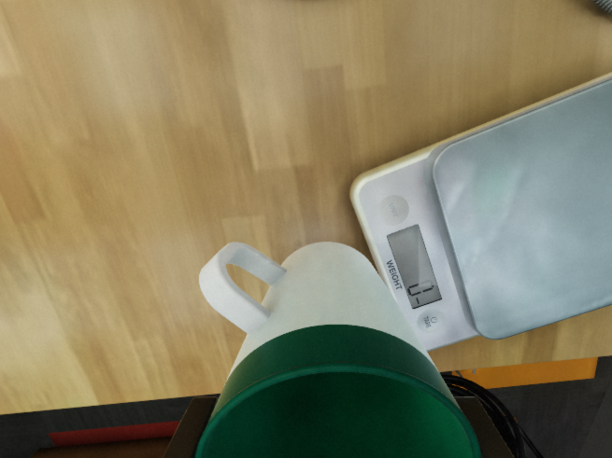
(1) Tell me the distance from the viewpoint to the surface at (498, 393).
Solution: 113.6 centimetres
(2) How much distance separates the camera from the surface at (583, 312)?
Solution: 18.1 centimetres
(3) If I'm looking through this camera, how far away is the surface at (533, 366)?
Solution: 108.4 centimetres
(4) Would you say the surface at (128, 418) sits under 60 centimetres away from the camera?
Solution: no
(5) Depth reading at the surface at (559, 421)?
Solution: 116.7 centimetres
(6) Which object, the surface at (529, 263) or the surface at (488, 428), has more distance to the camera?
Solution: the surface at (529, 263)
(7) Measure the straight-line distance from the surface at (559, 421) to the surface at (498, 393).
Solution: 34.2 centimetres
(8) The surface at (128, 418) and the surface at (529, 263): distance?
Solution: 167.6 centimetres
